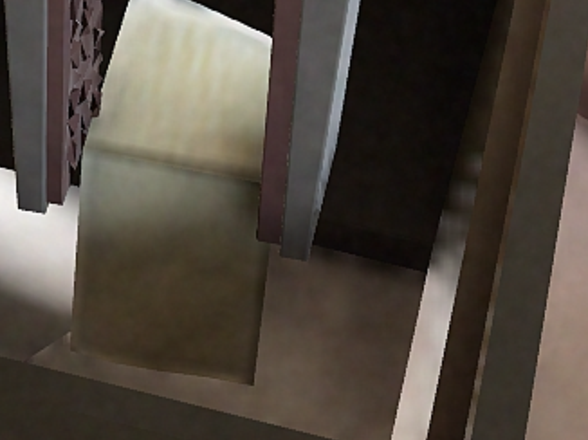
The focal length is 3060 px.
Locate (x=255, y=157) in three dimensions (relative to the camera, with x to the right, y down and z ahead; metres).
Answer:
(-0.005, -0.008, 0.381)

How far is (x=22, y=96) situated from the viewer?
1.181ft

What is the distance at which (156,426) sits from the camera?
30.8 centimetres

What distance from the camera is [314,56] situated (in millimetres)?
346

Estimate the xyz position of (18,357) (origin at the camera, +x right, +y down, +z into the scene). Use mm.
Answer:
(-46, 23, 515)

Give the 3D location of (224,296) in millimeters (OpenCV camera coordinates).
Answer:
(-9, 10, 391)

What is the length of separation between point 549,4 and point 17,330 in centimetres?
16.2

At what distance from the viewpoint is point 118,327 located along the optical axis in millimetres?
398

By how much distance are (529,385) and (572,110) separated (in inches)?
2.10

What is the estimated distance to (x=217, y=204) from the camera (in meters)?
0.382

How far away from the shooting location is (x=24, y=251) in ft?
1.773

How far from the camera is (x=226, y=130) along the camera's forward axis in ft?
1.257

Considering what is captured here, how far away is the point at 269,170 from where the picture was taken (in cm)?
36.2

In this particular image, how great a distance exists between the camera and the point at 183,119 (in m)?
0.384
